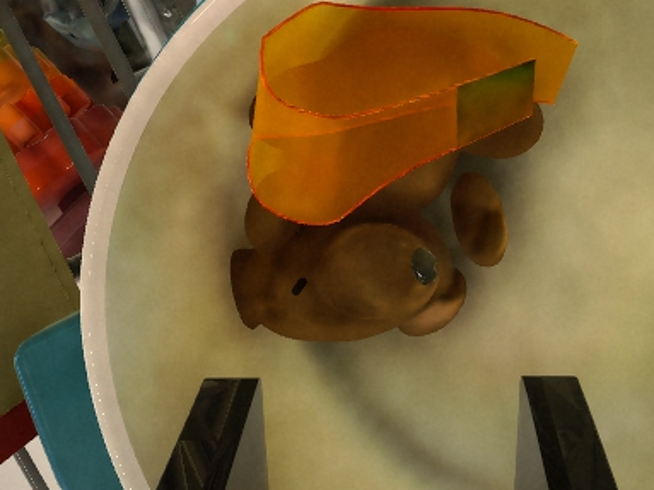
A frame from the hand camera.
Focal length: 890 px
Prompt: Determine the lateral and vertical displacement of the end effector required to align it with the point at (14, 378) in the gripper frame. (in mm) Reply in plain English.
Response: You'd move 70 mm to the left and 11 mm down.

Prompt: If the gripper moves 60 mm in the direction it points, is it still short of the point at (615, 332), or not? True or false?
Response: False

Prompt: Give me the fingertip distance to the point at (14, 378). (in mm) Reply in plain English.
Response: I'd put it at 81 mm.

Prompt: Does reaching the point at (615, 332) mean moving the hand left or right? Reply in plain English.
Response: It's right for the point at (615, 332).

